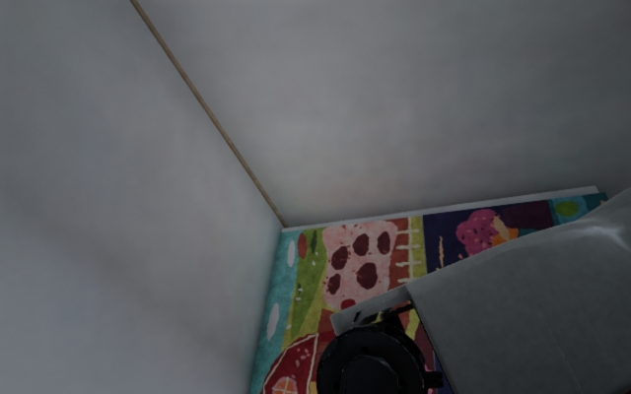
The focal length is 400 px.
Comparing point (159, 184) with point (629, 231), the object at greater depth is point (159, 184).
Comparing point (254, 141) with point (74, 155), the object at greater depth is point (254, 141).
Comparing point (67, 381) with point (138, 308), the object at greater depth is point (138, 308).
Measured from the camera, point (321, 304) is 545 mm away.
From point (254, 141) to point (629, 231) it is 424 mm.
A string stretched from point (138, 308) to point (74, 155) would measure 144 mm.
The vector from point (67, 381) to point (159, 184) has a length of 190 mm.
